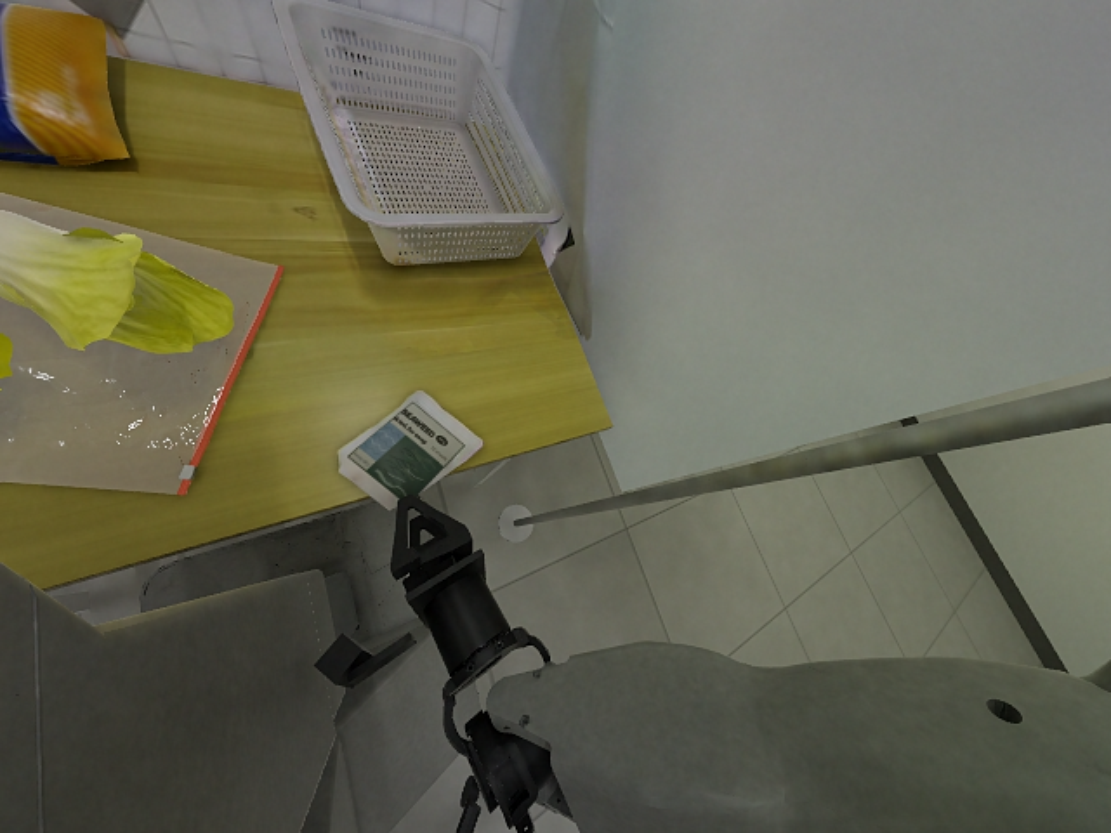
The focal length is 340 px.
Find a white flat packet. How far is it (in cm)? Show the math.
Position in the image: (424, 452)
Edge pixels: (381, 418), (432, 484)
Span in pixels = √((432 - 381)² + (484 - 418)²) = 83 px
Real span ≈ 9.2 cm
Distance = focal length × real span / span in pixels = 340 × 9.2 / 83 = 37.7 cm
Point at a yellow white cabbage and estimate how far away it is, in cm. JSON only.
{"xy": [158, 301], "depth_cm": 31.7}
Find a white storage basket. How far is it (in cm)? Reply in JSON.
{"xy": [302, 18], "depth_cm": 41.3}
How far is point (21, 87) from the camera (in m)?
0.319
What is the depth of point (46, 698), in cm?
9.2
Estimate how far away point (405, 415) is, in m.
0.389
